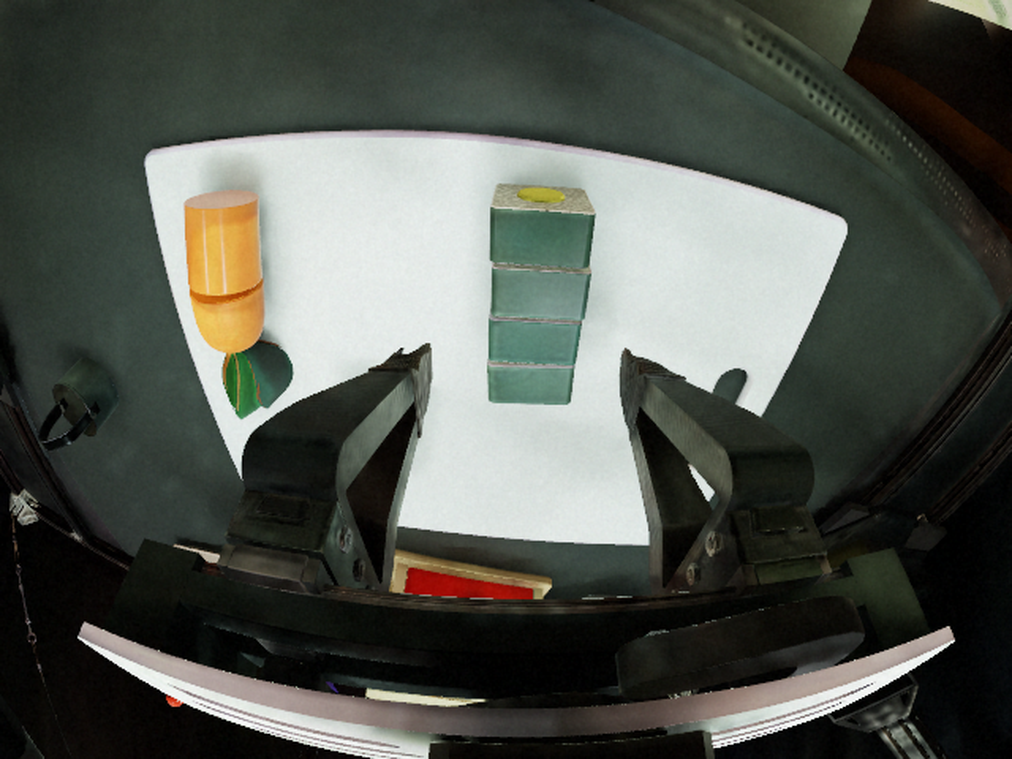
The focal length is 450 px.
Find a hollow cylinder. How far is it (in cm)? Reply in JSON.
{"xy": [92, 391], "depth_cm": 24.3}
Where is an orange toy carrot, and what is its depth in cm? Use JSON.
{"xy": [250, 370], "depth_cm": 21.6}
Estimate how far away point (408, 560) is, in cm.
36.0
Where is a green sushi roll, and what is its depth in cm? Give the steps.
Position in the image: (538, 233)
Edges: (490, 222), (594, 229)
Apparent span = √((594 - 490)² + (229 - 222)²) = 104 px
True span ≈ 3.6 cm
Distance = focal length × true span / apparent span = 450 × 3.6 / 104 = 15.6 cm
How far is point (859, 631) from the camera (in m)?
0.041
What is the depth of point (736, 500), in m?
0.073
